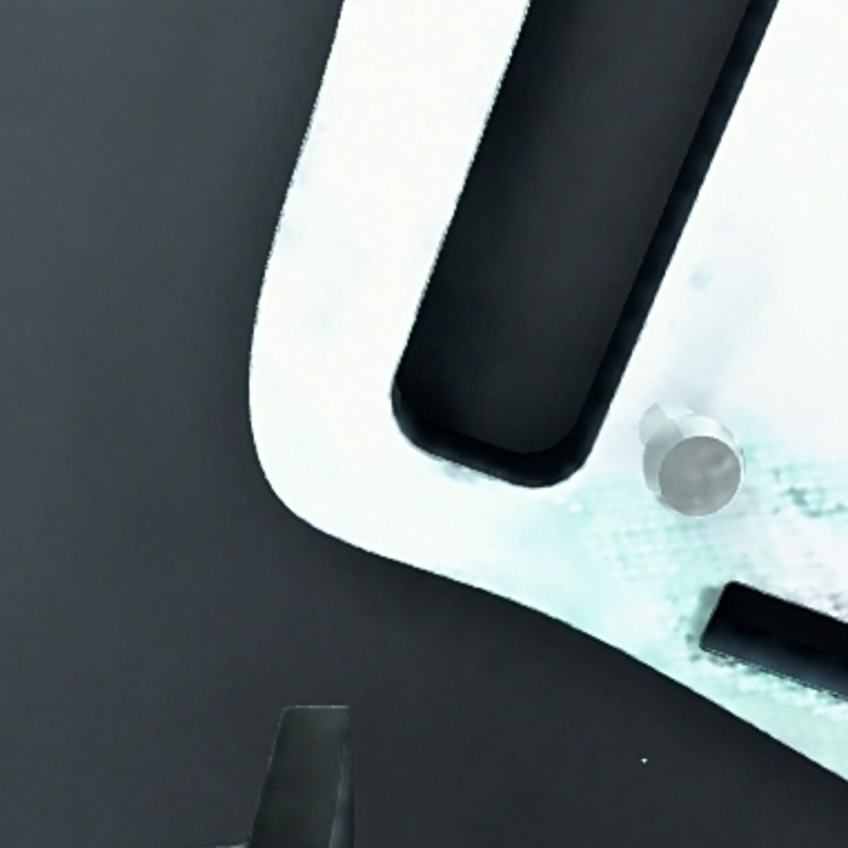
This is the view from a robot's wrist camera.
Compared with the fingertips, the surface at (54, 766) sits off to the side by 9.4 cm to the left.
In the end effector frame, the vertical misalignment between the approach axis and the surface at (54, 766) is 2.6 cm down.
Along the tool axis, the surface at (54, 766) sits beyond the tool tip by 4.9 cm.
